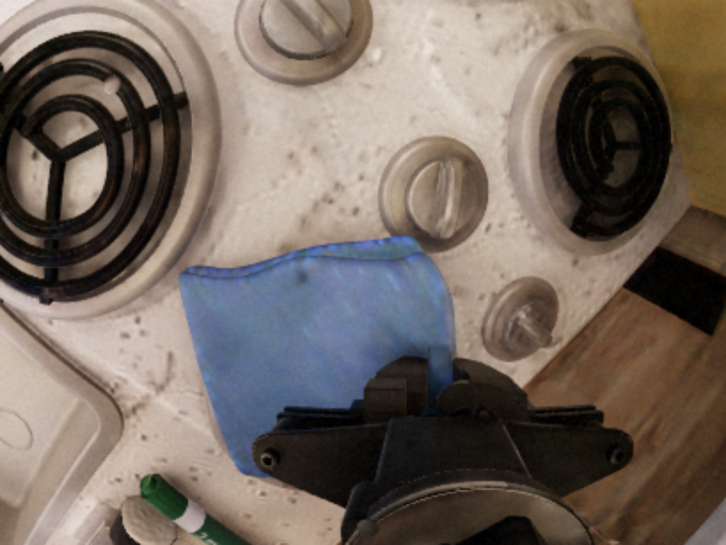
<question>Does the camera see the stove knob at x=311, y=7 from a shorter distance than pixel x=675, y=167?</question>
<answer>Yes.</answer>
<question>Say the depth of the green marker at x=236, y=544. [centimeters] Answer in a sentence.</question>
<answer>The green marker at x=236, y=544 has a depth from the camera of 19.8 centimeters.</answer>
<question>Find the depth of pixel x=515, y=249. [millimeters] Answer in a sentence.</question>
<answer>The range from the camera to pixel x=515, y=249 is 201 millimeters.</answer>
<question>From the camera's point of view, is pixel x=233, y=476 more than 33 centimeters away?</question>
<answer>No.</answer>
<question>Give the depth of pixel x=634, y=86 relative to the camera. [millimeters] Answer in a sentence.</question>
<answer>The camera sees pixel x=634, y=86 at a depth of 165 millimeters.</answer>
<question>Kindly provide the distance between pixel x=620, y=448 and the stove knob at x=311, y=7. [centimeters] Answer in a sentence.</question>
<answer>The straight-line distance between pixel x=620, y=448 and the stove knob at x=311, y=7 is 16.5 centimeters.</answer>
